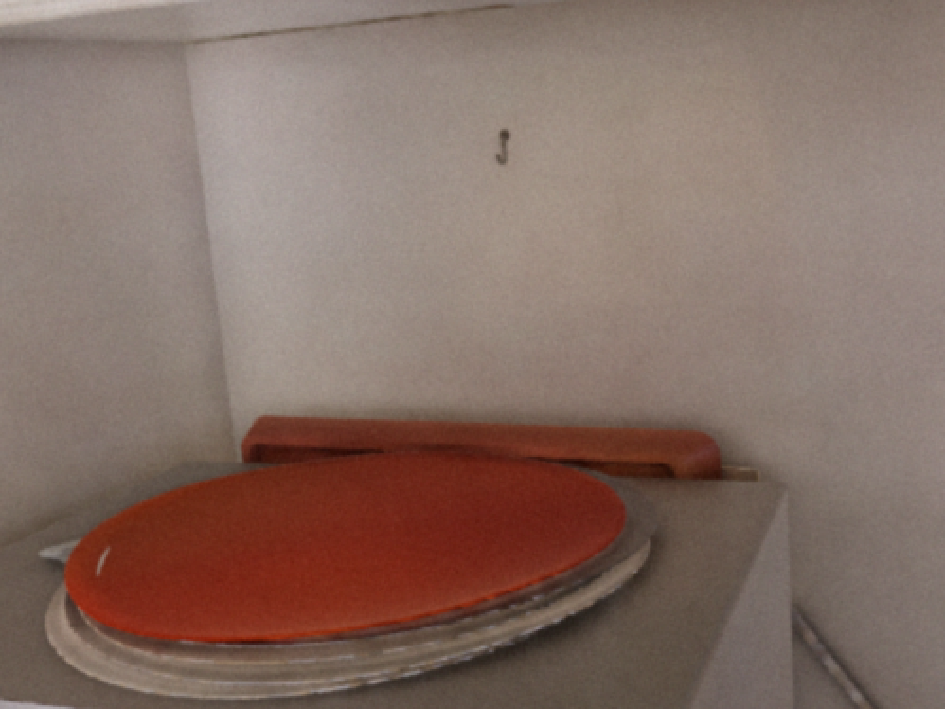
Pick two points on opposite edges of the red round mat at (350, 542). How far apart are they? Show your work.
Real size ~ 37.4 cm
Edge pixels: (65, 583), (622, 504)
Apparent size = sqrt((622 - 65)**2 + (583 - 504)**2) = 563 px
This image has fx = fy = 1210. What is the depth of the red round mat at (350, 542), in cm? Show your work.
Depth = focal length * real size / apparent size = 1210 * 37.4 / 563 = 80.4 cm
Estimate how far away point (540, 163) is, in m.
1.019
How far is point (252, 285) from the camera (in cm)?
117.3
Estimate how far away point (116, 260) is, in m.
1.075
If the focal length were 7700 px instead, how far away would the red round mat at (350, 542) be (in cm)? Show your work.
Depth = focal length * real size / apparent size = 7700 * 37.4 / 563 = 511.5 cm
